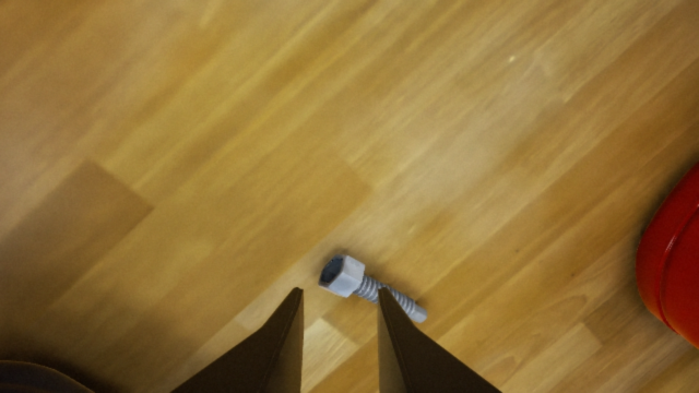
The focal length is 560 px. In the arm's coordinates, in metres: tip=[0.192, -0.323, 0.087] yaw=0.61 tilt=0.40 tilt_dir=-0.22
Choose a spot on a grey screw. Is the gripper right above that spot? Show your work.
Grey screw: pixel (332, 275)
Where the gripper would land: (298, 210)
Error right in the image ≈ 0.012 m
Error up in the image ≈ -0.029 m
Image right, in the arm's axes = (cos(yaw), sin(yaw)) = (cos(0.61), sin(0.61)) = (0.820, 0.573)
Image up, in the arm's axes = (-sin(yaw), cos(yaw)) = (-0.573, 0.820)
Move = error right * image right + error up * image up = 0.012 * (0.820, 0.573) + (-0.029) * (-0.573, 0.820) = (0.026, -0.017) m
Goal = tip + move = (0.192, -0.323) + (0.026, -0.017) = (0.218, -0.340) m
Length of the move = sqrt(0.026^2 + (-0.017)^2) = 0.031 m
Lined up (within 0.02 m)? 0.031 >= 0.02, so no
